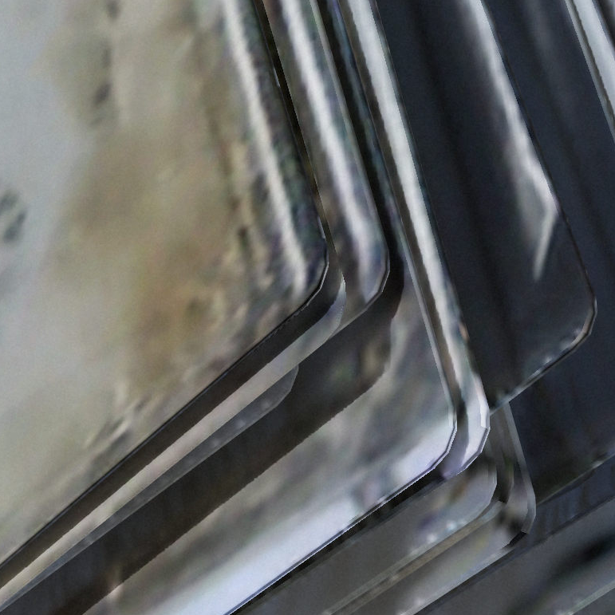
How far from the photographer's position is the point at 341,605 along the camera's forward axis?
458 millimetres

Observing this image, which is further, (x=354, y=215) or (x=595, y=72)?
(x=595, y=72)

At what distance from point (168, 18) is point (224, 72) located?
0.028 metres

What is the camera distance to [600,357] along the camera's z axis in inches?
18.31

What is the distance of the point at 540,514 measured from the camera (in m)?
0.483

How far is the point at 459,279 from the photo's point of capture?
17.64 inches

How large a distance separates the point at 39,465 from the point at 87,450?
17 millimetres

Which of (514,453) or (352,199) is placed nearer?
(352,199)

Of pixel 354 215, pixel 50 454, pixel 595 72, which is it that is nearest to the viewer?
pixel 354 215

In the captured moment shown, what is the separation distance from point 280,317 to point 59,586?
0.097 meters

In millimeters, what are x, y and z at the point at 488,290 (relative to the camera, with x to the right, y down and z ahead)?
(38, -3, 440)

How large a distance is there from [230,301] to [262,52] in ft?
0.166

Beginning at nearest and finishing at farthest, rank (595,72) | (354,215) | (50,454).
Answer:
(354,215), (50,454), (595,72)

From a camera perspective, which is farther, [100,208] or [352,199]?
[100,208]

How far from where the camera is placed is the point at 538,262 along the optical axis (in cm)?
43.1

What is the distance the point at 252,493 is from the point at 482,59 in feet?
0.371

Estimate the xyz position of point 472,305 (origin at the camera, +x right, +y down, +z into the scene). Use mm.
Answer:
(34, 0, 443)

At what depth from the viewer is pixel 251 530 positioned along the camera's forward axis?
0.409 m

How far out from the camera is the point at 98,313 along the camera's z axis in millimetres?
432

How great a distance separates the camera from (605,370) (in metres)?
0.463

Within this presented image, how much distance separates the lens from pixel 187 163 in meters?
0.426

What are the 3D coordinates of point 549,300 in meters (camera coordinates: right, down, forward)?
(0.048, -0.001, 0.425)

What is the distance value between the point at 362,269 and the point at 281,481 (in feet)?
0.147
